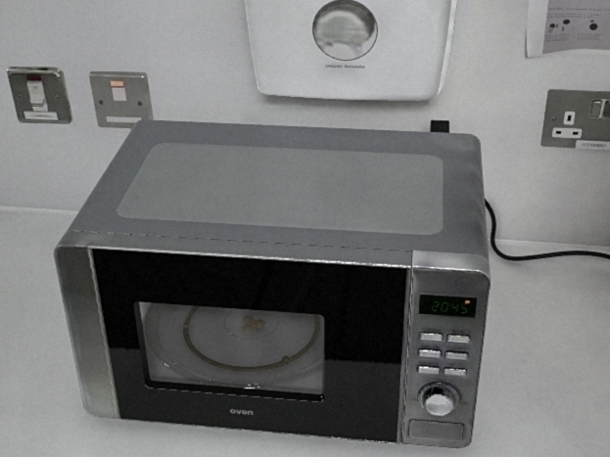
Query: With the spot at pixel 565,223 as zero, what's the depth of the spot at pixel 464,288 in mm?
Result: around -438 mm
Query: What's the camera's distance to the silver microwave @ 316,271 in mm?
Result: around 893 mm
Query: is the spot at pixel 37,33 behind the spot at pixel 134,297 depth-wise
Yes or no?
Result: yes
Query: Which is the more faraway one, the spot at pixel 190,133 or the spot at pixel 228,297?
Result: the spot at pixel 190,133
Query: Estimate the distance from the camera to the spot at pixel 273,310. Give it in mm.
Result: around 927 mm
